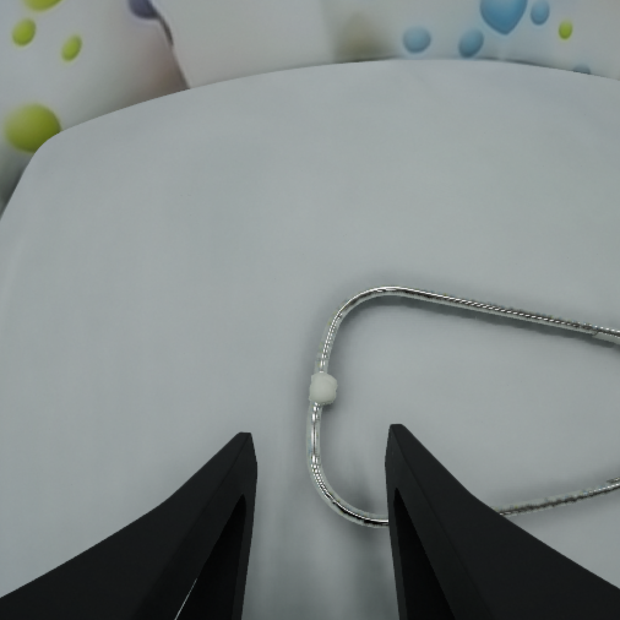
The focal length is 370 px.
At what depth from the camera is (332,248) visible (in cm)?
16.1

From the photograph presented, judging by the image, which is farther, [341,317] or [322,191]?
[322,191]

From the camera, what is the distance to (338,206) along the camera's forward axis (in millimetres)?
173

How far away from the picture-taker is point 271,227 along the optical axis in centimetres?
16.9

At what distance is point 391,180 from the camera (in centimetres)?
18.1

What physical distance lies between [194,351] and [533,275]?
0.151 m

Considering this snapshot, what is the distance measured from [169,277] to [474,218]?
148mm

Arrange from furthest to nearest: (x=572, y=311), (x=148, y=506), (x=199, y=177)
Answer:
(x=199, y=177), (x=572, y=311), (x=148, y=506)

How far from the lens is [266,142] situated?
204mm

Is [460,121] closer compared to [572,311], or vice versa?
[572,311]

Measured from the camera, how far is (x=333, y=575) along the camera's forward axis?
9.8 centimetres

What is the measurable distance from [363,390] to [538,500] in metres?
0.075

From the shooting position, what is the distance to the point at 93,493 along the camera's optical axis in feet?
0.368

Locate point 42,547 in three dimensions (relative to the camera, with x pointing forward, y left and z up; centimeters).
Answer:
(10.0, 10.8, -9.6)

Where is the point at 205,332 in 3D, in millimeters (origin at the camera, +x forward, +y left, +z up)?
(144, 42, -9)

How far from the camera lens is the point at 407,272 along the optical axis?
15.2 centimetres

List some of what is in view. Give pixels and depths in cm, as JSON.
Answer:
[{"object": "stethoscope", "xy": [327, 393], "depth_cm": 11.9}]

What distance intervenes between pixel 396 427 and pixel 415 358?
6.0cm
